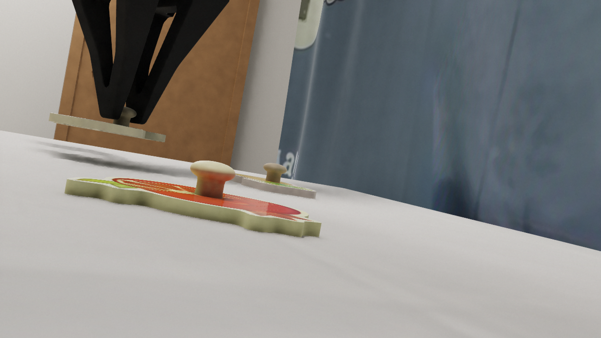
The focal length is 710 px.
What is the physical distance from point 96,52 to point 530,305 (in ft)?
0.893

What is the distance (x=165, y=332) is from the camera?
2.78 inches

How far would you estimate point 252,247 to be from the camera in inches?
5.63

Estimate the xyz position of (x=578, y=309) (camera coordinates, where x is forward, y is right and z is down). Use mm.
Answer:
(139, 54, 27)

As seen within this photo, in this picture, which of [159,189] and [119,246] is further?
[159,189]

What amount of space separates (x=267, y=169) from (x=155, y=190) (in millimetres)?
196

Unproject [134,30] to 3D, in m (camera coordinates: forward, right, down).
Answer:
(0.325, -0.075, -0.063)

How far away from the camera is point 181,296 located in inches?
3.45

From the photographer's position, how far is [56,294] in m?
0.078

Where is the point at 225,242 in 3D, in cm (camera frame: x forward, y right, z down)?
(14.2, -1.5, 1.5)

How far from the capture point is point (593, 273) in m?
0.226

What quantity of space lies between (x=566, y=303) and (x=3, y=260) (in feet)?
0.355

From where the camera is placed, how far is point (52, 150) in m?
0.370

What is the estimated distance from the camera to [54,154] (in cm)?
34.0

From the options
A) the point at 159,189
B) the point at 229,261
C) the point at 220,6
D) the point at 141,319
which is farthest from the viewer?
the point at 220,6

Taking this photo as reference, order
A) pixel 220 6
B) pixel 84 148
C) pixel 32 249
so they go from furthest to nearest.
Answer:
pixel 84 148, pixel 220 6, pixel 32 249

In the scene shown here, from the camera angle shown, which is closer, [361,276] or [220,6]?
[361,276]

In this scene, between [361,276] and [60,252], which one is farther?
[361,276]

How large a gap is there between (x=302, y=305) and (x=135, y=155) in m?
0.432

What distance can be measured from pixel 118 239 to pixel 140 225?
0.074 ft

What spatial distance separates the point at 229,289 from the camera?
97mm

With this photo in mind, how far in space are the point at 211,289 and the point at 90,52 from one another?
0.285m

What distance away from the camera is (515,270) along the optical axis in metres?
0.191
